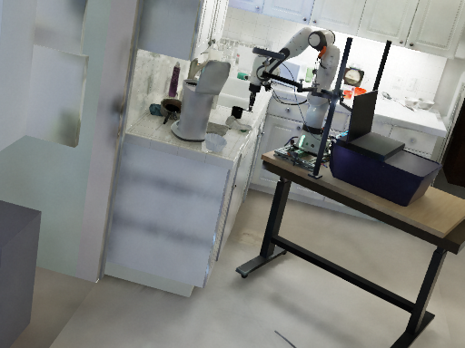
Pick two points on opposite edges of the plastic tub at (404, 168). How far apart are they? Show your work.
Real size ~ 58.1 cm
Edges: (330, 149), (428, 187)
Size in the image = sqrt((428 - 330)**2 + (187 - 149)**2) = 105 px
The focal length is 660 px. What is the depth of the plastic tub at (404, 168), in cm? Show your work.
Depth = focal length * real size / size in the image = 660 * 58.1 / 105 = 365.2 cm
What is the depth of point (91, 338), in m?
3.40
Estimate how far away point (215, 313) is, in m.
3.82
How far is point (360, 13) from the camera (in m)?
5.13
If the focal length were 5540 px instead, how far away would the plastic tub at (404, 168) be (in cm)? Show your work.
Depth = focal length * real size / size in the image = 5540 * 58.1 / 105 = 3065.5 cm
